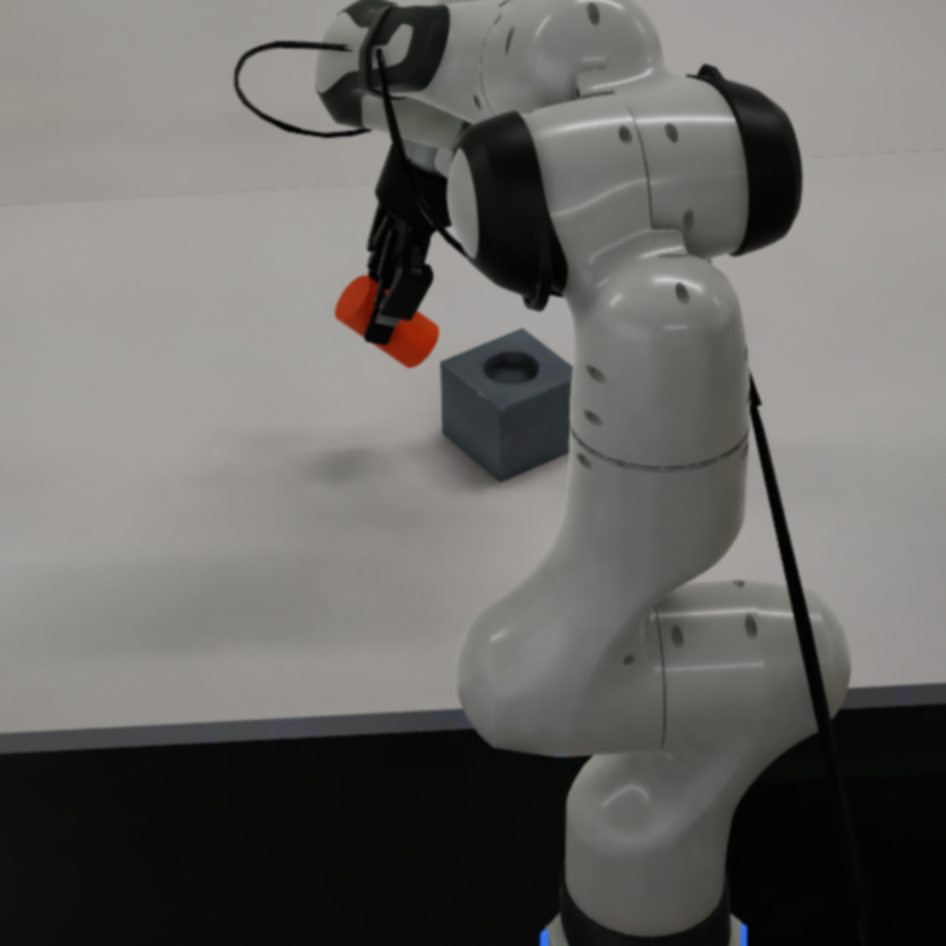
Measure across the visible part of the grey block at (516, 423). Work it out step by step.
True span ≈ 11.9 cm
Opposite edges: (484, 343), (535, 468)
Span in pixels = √((535 − 484)² + (468 − 343)²) = 135 px
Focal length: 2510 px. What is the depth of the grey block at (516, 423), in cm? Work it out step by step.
Depth = focal length × true span ÷ span in pixels = 2510 × 11.9 ÷ 135 = 221.3 cm
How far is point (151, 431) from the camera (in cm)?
227.8
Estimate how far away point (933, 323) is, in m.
2.337
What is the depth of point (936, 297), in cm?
237.1
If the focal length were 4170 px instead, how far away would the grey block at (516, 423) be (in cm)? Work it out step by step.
Depth = focal length × true span ÷ span in pixels = 4170 × 11.9 ÷ 135 = 367.6 cm
